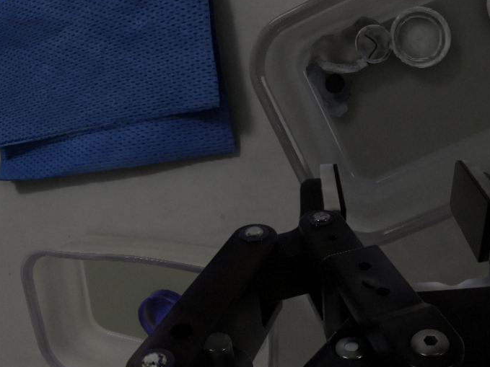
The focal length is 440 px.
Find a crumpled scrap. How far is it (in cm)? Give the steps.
Position in the image: (368, 34)
Opposite edges: (318, 64), (388, 32)
Span in the image = √((388 − 318)² + (64 − 32)²) = 77 px
Actual span ≈ 4.0 cm
Distance = focal length × actual span / span in the image = 440 × 4.0 / 77 = 22.9 cm
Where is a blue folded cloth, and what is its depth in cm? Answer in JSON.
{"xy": [92, 79], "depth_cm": 25.0}
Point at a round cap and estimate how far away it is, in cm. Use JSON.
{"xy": [411, 38], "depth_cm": 22.6}
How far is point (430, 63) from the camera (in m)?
0.222
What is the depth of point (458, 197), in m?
0.154
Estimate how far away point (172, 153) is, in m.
0.255
